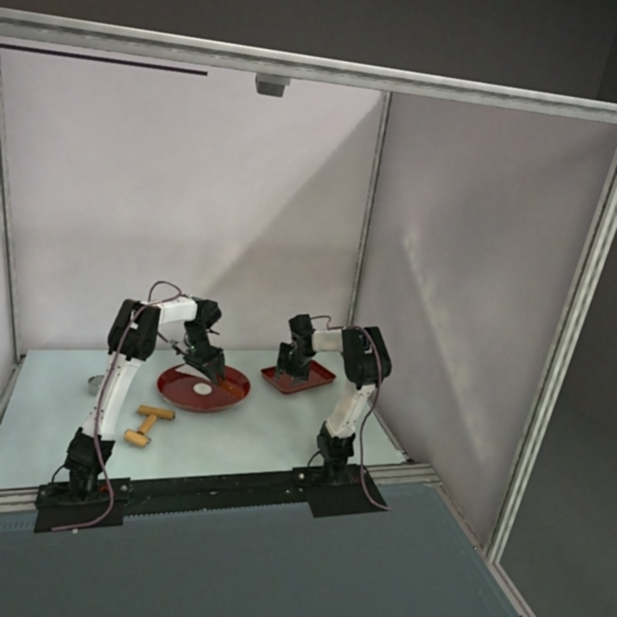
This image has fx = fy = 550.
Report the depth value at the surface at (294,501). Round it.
Its depth is about 1.4 metres.
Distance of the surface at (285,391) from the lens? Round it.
I'd say 1.8 metres.
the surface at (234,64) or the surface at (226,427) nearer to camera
The surface at (234,64) is nearer.
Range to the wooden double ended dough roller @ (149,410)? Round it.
The camera is 1.6 metres from the wooden double ended dough roller @ (149,410).
